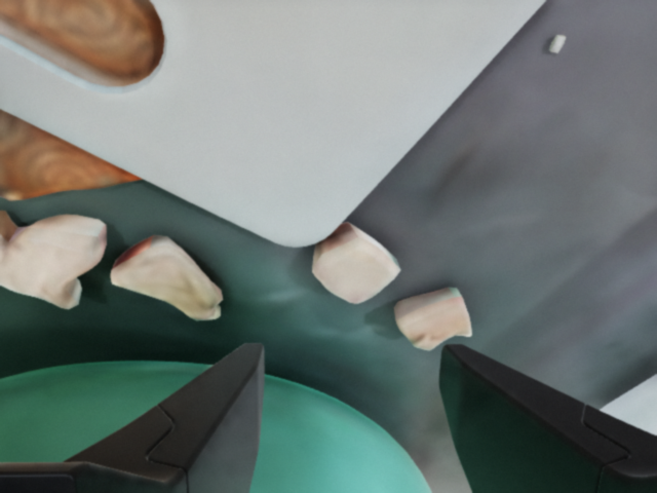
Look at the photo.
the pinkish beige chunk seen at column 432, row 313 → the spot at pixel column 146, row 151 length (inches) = 4.1
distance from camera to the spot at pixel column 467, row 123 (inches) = 5.5
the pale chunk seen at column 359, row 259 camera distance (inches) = 6.2
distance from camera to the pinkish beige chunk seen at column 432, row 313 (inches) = 6.9
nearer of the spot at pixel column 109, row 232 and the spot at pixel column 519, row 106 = spot at pixel column 519, row 106
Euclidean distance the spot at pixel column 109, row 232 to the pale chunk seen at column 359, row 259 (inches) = 3.0
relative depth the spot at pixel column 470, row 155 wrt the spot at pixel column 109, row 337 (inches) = -1.7
